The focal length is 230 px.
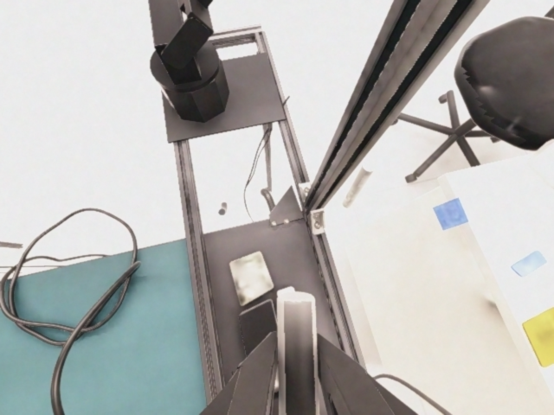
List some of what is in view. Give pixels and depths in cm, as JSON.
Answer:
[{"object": "light blue rectangle", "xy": [530, 264], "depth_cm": 33.8}, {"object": "black cable", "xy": [9, 312], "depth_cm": 27.1}]

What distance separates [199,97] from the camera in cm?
30.5

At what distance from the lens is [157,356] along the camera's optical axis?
11.07 inches

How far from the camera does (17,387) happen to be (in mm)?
271

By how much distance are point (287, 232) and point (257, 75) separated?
0.27m

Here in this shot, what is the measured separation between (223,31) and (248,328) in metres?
0.49

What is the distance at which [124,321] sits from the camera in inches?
11.50

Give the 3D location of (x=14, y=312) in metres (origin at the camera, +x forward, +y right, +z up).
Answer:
(0.284, -0.332, -0.133)

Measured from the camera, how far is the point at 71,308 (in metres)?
0.30

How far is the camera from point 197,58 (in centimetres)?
30.0

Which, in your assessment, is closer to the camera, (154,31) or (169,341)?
(154,31)

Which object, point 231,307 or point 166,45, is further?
point 231,307

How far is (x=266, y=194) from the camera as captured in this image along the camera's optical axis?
34.0cm

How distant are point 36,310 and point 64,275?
5.1 centimetres

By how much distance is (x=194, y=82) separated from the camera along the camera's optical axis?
0.948 feet

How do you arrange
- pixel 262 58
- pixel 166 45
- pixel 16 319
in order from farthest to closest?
pixel 262 58 → pixel 16 319 → pixel 166 45

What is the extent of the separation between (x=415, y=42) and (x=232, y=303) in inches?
12.18

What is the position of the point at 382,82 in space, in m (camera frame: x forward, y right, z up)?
(0.096, 0.045, 0.053)
